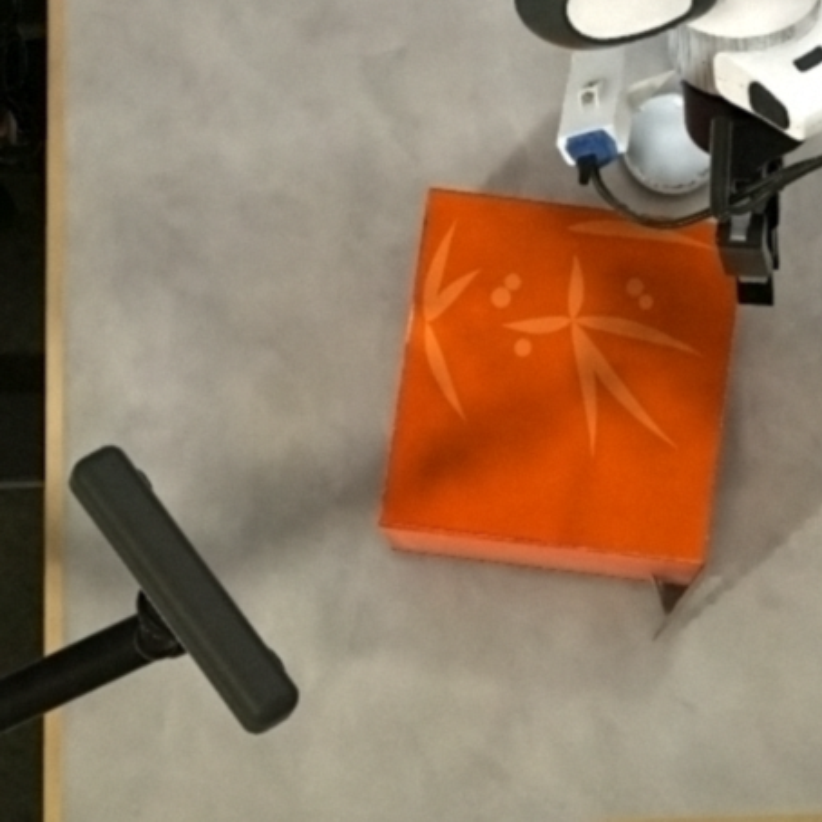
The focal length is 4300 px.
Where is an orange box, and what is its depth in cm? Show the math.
Pixel: (607, 384)
Edge pixels: (539, 568), (584, 206)
Size in the image = √((584 − 539)² + (568 − 206)²) = 365 px
True size ≈ 22.3 cm
Depth = focal length × true size ÷ size in the image = 4300 × 22.3 ÷ 365 = 262.7 cm
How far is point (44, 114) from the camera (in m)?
3.54
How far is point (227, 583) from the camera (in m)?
2.68
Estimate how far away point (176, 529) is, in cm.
225.3
